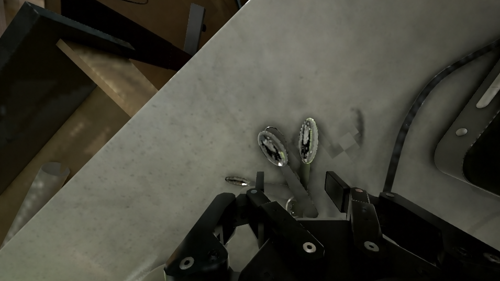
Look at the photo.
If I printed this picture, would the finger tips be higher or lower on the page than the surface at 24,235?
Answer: Higher.
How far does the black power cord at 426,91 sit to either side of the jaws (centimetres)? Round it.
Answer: 13 to the right
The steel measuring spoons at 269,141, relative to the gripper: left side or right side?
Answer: left
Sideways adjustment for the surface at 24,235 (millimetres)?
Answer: 362 to the left
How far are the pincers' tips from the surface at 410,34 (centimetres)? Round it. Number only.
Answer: 18
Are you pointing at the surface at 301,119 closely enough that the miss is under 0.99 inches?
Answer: No.
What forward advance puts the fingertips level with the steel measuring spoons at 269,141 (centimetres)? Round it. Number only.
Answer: 2
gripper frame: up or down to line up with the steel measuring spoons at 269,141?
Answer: up
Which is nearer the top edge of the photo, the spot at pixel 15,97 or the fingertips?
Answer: The spot at pixel 15,97.
